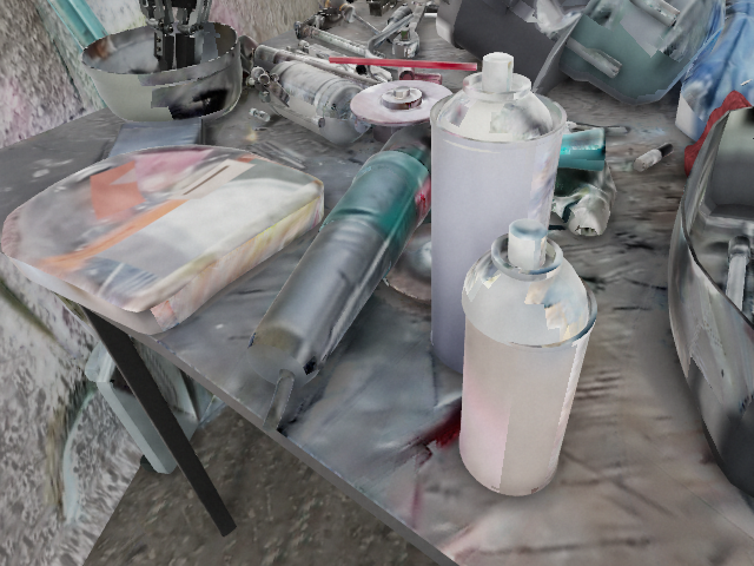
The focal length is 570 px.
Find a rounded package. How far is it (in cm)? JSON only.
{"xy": [72, 236], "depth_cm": 48.7}
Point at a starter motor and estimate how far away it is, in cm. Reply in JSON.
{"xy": [301, 97], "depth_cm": 61.4}
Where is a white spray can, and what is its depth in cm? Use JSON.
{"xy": [527, 290], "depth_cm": 21.9}
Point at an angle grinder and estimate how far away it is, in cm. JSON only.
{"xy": [310, 298], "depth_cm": 35.3}
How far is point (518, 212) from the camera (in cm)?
28.4
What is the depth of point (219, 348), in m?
0.399
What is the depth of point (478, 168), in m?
0.270
